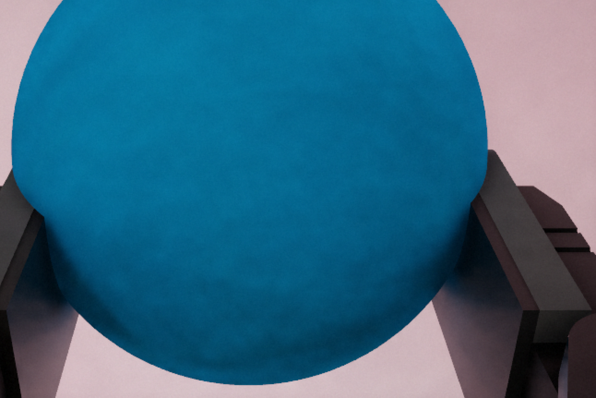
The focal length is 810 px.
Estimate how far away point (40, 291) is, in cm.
9.1
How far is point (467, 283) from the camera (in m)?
0.097
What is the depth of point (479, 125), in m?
0.096
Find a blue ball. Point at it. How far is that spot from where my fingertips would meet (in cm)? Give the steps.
Where the fingertips would meet: at (257, 223), depth ~ 11.2 cm
Blue ball: at (284, 126), depth ~ 8.1 cm
Forward = object depth - fingertip depth = 8.1 - 11.2 = -3.1 cm
Right of the fingertips ~ 0.2 cm
Down from the fingertips ~ -1.1 cm
Total distance = sqrt(forward**2 + right**2 + down**2) = sqrt((-3.1)**2 + 0.2**2 + (-1.1)**2) = 3.3 cm
